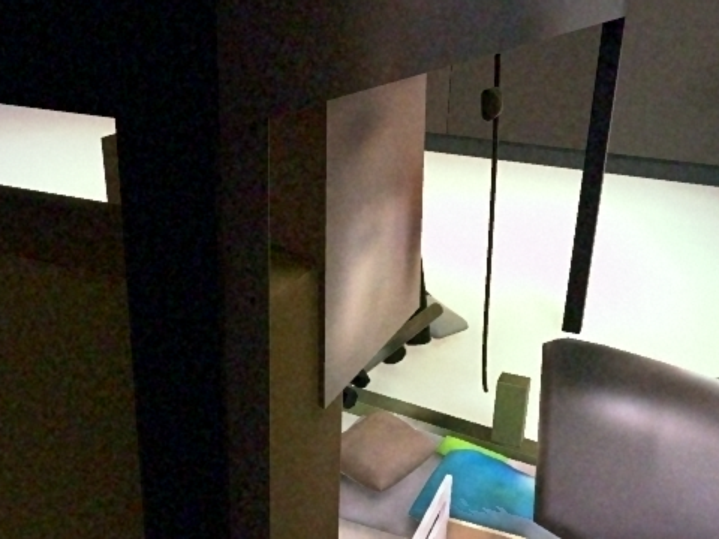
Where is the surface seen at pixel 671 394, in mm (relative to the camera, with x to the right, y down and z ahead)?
(128, 51, 336)

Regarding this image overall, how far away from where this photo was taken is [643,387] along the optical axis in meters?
0.343

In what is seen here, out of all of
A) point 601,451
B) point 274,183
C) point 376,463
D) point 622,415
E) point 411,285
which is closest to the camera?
point 601,451

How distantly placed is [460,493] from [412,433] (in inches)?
7.17

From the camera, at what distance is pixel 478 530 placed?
3.481 ft

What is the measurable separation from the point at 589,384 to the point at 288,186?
0.159 m

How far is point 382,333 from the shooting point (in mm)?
466

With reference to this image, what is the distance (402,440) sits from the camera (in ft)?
4.078

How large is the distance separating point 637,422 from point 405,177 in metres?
0.196

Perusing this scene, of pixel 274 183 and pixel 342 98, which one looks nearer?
pixel 342 98

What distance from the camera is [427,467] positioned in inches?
49.84

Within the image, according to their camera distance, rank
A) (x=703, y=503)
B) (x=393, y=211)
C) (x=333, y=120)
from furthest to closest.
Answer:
1. (x=393, y=211)
2. (x=333, y=120)
3. (x=703, y=503)

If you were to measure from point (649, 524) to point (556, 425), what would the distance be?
0.211 feet

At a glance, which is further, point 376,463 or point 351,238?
point 376,463

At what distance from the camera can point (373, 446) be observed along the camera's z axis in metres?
1.224

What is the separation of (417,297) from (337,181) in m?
0.171

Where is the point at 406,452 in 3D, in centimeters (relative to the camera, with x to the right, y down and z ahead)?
(7.0, 27.4, 122.9)

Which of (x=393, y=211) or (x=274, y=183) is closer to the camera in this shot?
(x=274, y=183)

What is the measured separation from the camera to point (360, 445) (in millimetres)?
1232

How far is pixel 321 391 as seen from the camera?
39.8 cm

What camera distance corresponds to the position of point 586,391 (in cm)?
34.4

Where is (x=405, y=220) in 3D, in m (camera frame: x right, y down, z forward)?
(0.026, -0.028, 0.470)

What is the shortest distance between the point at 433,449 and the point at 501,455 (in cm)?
10.8
